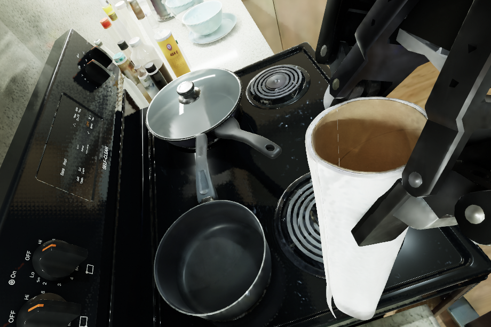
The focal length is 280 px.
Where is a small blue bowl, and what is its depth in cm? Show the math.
Position in the image: (195, 21)
Opposite edges: (187, 27), (221, 10)
Apparent span = √((221 - 187)² + (27 - 10)²) = 38 px
Real span ≈ 15.7 cm
Distance = focal length · real span / apparent span = 280 · 15.7 / 38 = 115.7 cm
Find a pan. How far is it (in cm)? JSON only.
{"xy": [229, 133], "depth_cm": 65.4}
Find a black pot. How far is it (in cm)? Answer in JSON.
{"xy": [226, 279], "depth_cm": 51.3}
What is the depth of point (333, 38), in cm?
12.8
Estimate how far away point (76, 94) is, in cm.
59.8
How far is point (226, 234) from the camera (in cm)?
56.5
